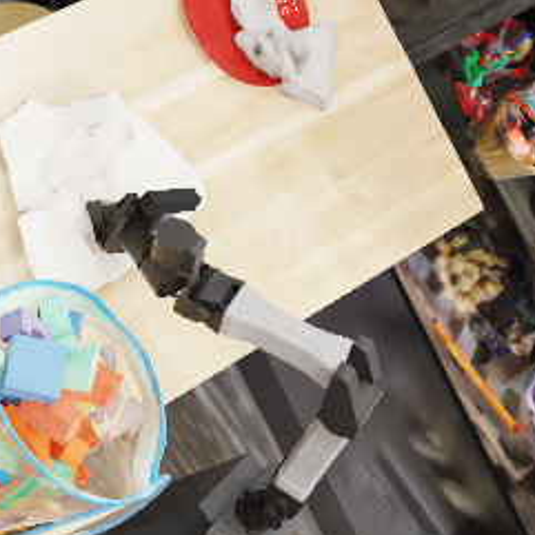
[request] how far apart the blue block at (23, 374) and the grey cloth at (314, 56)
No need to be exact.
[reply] Close to 104 cm.
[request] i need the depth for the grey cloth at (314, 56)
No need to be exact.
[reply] The camera is 453 cm from the grey cloth at (314, 56).
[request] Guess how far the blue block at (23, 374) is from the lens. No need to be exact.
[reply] Approximately 364 cm.
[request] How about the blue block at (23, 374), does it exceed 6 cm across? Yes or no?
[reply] Yes
